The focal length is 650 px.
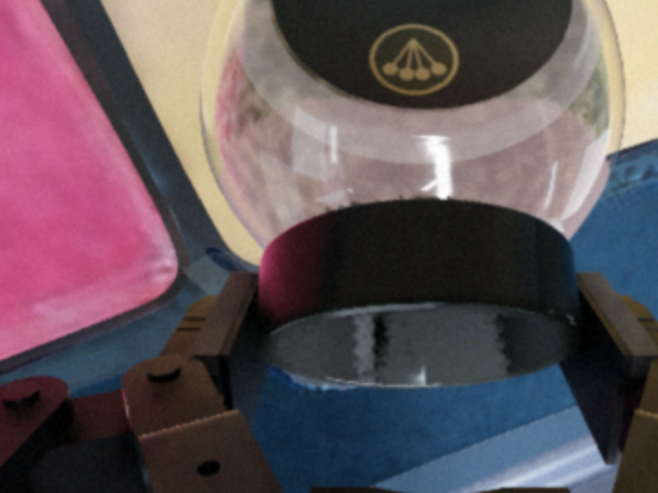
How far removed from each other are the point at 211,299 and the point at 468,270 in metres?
0.06

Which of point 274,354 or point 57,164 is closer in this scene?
point 274,354

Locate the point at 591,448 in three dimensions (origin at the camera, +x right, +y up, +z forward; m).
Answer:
(0.235, -0.181, 0.564)

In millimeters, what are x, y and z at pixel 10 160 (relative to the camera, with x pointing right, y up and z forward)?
(-108, 29, 233)

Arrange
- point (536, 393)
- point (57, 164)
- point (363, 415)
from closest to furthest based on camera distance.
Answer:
point (57, 164), point (363, 415), point (536, 393)

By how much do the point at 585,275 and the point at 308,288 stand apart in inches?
2.34

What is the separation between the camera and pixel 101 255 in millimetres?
263

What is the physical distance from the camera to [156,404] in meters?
0.09

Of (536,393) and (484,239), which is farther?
(536,393)

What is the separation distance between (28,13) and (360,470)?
0.31 meters

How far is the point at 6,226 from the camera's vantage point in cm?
24.7

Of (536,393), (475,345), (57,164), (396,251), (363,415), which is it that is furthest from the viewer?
(536,393)

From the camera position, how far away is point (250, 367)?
0.406 ft

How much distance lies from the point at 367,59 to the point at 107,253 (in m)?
0.18

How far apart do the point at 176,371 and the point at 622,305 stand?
3.13 inches

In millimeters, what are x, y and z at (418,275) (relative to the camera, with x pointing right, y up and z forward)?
(14, -5, 102)

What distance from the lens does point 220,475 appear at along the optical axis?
7.1 cm

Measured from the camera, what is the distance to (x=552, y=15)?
4.65 inches

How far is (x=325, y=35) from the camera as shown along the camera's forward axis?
0.392 feet

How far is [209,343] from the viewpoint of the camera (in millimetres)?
110

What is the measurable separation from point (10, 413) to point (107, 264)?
0.18 metres

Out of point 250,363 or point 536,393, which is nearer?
point 250,363

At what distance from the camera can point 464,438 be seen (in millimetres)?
413
